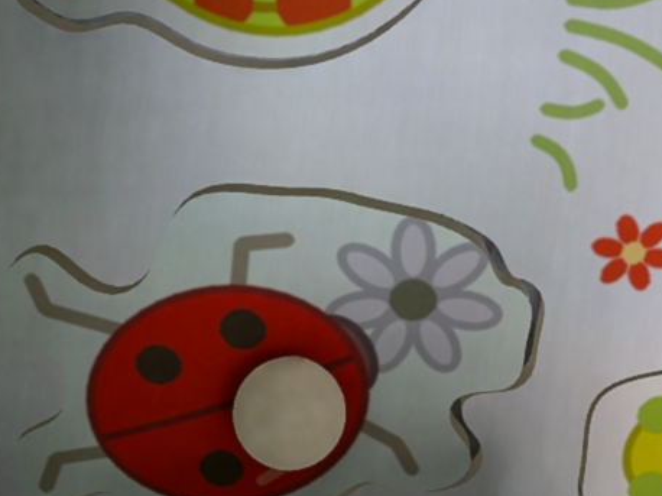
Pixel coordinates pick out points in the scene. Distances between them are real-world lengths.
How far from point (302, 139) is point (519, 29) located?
2.6 cm

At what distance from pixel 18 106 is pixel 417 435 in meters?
0.060

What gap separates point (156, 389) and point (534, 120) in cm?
5.5

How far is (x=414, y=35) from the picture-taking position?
12.3 cm

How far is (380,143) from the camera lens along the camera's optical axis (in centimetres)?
12.8

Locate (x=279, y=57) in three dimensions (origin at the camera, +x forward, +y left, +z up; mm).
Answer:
(125, 5, 20)

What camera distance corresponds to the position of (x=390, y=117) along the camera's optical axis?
0.127 meters

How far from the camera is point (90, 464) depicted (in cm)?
14.7

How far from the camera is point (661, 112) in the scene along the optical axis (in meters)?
0.125

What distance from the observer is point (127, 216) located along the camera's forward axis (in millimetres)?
133

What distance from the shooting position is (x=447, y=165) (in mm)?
129

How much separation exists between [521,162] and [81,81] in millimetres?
48

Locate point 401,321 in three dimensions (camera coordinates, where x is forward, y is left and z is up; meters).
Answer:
(0.137, -0.008, -0.009)

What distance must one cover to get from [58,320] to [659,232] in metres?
0.069

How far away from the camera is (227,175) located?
0.131 meters

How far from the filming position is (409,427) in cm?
14.3

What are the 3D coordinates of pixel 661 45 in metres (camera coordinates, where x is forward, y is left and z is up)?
(0.122, -0.035, 0.021)

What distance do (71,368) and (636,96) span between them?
0.072 m
